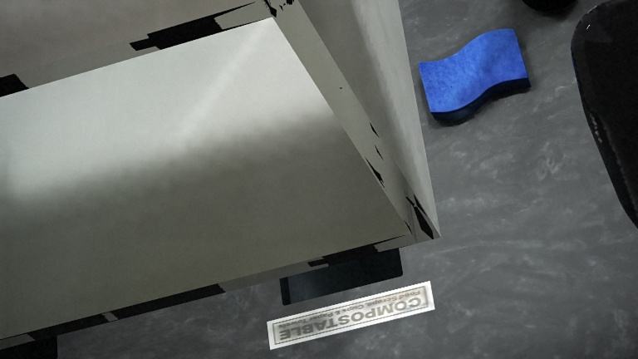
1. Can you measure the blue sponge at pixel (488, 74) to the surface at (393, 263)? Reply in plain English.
The segment joining the blue sponge at pixel (488, 74) and the surface at (393, 263) has a length of 0.68 m.
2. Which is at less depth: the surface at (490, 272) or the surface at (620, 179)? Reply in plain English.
Of the surface at (620, 179) and the surface at (490, 272), the one nearer the lens is the surface at (620, 179).
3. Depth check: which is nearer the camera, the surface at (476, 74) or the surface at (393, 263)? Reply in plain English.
Of the surface at (476, 74) and the surface at (393, 263), the one in front from the camera's view is the surface at (476, 74).
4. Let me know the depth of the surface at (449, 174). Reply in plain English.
Seen from the camera, the surface at (449, 174) lies at a depth of 1.69 m.
